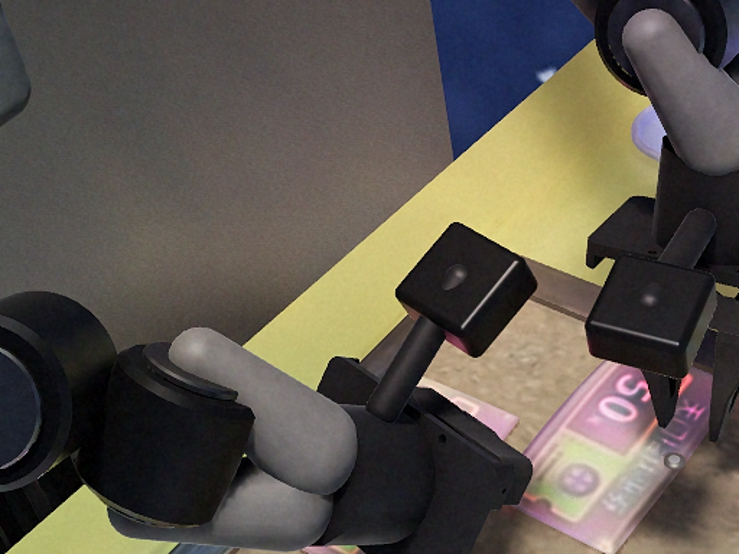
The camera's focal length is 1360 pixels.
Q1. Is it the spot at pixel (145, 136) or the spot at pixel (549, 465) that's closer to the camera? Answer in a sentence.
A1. Checking the spot at pixel (145, 136) against the spot at pixel (549, 465), the one with less depth is the spot at pixel (549, 465).

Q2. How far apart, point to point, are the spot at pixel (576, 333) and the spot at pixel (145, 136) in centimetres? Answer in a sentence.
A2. Taking depth into account, the spot at pixel (576, 333) and the spot at pixel (145, 136) are 164 centimetres apart.

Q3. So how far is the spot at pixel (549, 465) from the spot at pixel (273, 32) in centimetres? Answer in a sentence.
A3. From the spot at pixel (549, 465) to the spot at pixel (273, 32) it is 188 centimetres.

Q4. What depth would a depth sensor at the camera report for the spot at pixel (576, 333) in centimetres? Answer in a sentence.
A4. The camera depth at the spot at pixel (576, 333) is 76 centimetres.

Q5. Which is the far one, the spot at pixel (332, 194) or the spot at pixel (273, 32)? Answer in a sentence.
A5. Of the spot at pixel (332, 194) and the spot at pixel (273, 32), the camera is farther from the spot at pixel (273, 32).

